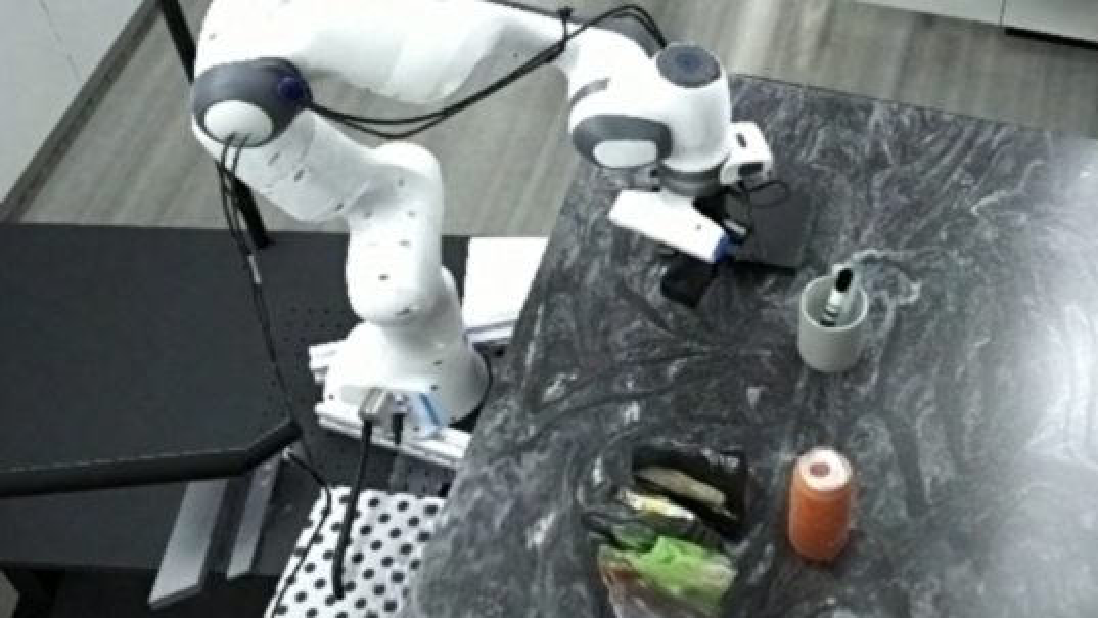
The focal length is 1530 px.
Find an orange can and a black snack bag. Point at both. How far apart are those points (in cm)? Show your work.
Orange can: at (829, 490), depth ≈ 161.4 cm
Black snack bag: at (704, 492), depth ≈ 172.4 cm
Difference across the image ≈ 13.0 cm
Depth difference = 172.4 - 161.4 = 11.0 cm
Total distance = √(difference across the image² + depth difference²) = √(13.0² + 11.0²) = 17.0 cm
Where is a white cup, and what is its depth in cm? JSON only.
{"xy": [822, 357], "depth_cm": 186.5}
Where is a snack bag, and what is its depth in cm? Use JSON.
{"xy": [677, 604], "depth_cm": 157.7}
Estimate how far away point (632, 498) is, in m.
1.650
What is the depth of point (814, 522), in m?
1.660
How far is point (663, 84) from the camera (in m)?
1.630
